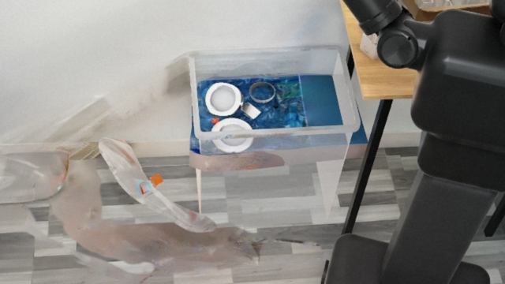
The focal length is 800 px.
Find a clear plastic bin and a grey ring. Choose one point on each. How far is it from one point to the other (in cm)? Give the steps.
Clear plastic bin: at (244, 189), depth ≈ 253.6 cm
Grey ring: at (262, 101), depth ≈ 249.9 cm
Gap in the image plane ≈ 28.3 cm
Depth gap = 253.6 - 249.9 = 3.7 cm
Total distance = sqrt(gap in the image plane^2 + depth gap^2) = sqrt(28.3^2 + 3.7^2) = 28.5 cm
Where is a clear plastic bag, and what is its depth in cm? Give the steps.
Location: (197, 222)
Edge pixels: (98, 142), (198, 232)
Size in pixels = sqrt((198 - 98)^2 + (232 - 142)^2) = 135 px
True size ≈ 42.8 cm
Distance from the camera = focal length * true size / size in pixels = 800 * 42.8 / 135 = 253.6 cm
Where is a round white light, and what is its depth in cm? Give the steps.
Location: (221, 95)
Edge pixels: (201, 99), (243, 99)
Size in pixels = 243 - 201 = 42 px
True size ≈ 13.1 cm
Distance from the camera = focal length * true size / size in pixels = 800 * 13.1 / 42 = 249.5 cm
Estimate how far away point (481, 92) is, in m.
1.600
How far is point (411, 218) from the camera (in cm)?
202.0
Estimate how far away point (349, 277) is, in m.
2.344
